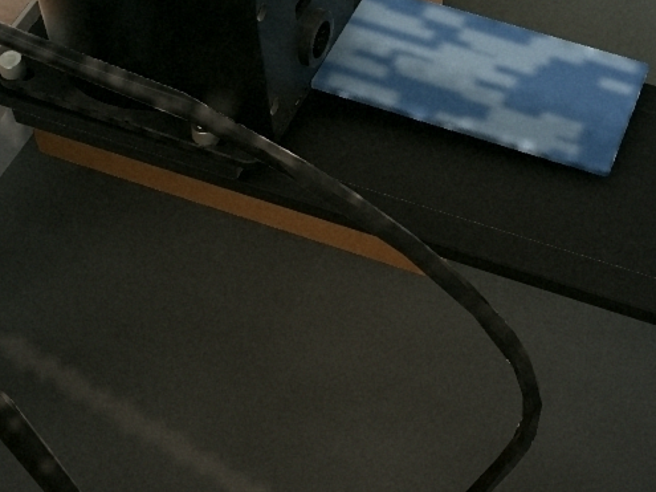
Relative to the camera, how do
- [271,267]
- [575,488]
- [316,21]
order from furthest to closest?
[271,267] > [575,488] > [316,21]

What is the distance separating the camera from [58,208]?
1447mm

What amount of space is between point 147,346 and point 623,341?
380 millimetres

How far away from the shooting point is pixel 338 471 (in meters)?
1.28

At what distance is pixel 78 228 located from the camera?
1.43m

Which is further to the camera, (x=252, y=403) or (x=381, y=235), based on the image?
(x=252, y=403)

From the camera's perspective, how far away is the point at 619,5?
1.11 metres

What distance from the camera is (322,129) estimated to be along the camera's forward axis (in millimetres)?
524

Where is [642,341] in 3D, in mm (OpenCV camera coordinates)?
(248, 75, 1328)

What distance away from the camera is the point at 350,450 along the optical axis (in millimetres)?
1288

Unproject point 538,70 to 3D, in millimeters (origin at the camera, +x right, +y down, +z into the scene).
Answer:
(66, -55, 523)

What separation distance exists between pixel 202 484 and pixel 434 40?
79.8 centimetres

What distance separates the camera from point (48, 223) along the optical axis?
1438 mm

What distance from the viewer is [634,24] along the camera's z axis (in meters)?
1.12

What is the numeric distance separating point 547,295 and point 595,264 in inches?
34.65

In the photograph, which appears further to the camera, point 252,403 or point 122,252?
point 122,252

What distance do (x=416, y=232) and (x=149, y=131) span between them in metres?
0.09
